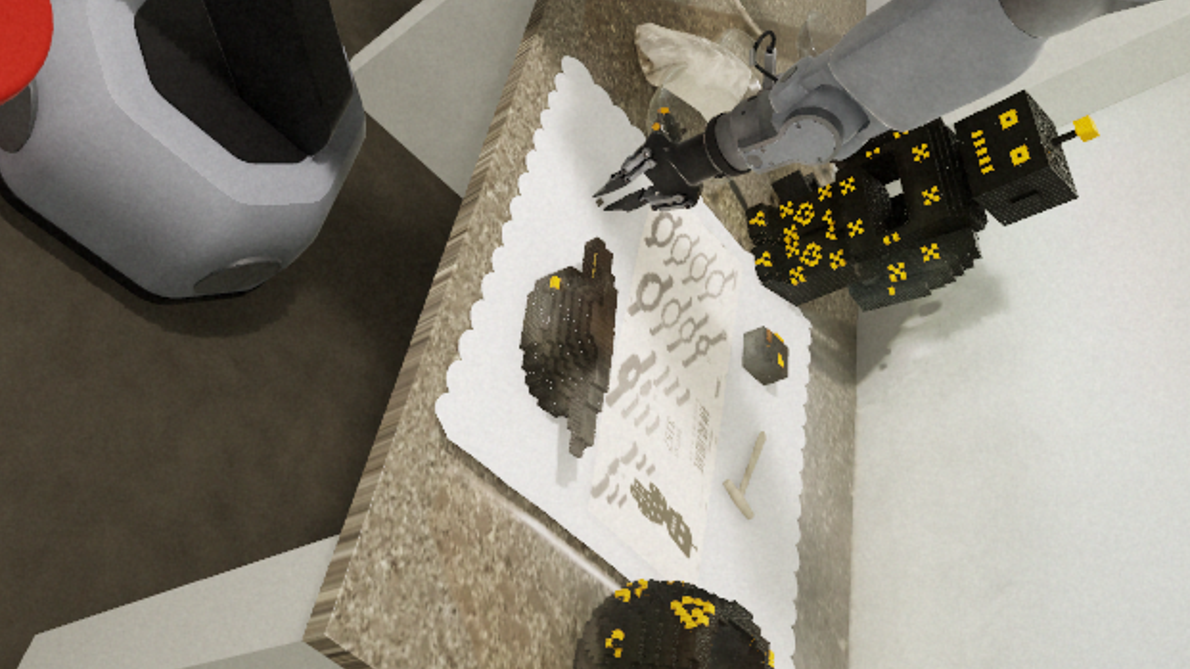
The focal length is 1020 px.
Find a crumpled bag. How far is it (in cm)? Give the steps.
Location: (706, 60)
Edge pixels: (636, 50), (748, 80)
Apparent size = √((748 − 636)² + (80 − 50)²) = 116 px
Actual size ≈ 17.2 cm
Distance from the camera = focal length × actual size / apparent size = 1020 × 17.2 / 116 = 151.2 cm
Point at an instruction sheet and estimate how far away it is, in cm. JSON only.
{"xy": [656, 451], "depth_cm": 110.6}
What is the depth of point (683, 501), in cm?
110.4
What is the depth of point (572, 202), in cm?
117.3
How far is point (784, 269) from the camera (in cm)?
144.2
